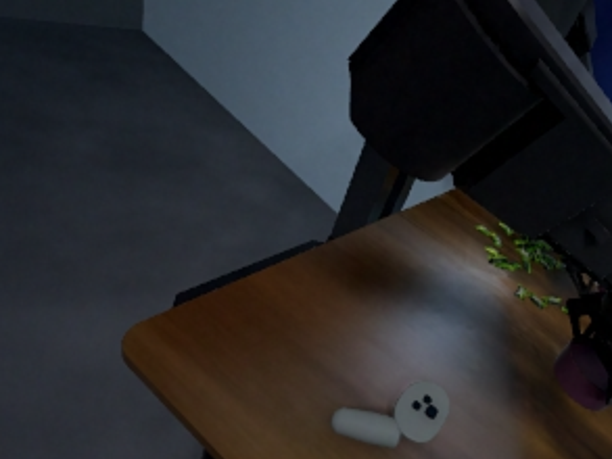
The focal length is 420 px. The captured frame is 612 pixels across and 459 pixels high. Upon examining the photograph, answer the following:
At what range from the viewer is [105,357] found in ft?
4.546

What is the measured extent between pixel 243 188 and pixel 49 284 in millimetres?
842

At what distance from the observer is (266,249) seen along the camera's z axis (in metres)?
1.868

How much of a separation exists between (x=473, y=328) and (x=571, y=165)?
538 mm

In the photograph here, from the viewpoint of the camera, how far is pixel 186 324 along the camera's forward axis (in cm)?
60.7

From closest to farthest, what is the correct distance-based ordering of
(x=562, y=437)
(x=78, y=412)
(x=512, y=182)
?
(x=512, y=182) < (x=562, y=437) < (x=78, y=412)

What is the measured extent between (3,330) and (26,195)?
58.2cm

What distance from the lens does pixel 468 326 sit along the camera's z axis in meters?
0.700

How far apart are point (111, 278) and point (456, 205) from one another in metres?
1.135

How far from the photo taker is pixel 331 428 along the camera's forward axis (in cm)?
51.9

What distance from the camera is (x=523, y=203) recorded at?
0.257 m

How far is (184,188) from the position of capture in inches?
80.95

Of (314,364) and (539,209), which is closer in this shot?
(539,209)

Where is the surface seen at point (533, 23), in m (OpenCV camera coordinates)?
(0.110, -0.101, 0.184)

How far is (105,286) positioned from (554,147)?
1.549 metres

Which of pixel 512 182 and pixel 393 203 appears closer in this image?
pixel 512 182

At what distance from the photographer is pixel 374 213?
937 millimetres

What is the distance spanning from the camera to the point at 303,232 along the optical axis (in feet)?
6.585

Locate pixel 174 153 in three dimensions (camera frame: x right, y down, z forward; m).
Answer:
(-0.518, -0.340, 2.242)

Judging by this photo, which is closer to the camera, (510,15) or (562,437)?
(510,15)

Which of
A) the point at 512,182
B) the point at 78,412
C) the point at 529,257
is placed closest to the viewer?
the point at 512,182

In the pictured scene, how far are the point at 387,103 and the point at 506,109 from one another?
0.212 ft

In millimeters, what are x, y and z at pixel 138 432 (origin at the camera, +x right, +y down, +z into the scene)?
(-380, 520, 1232)
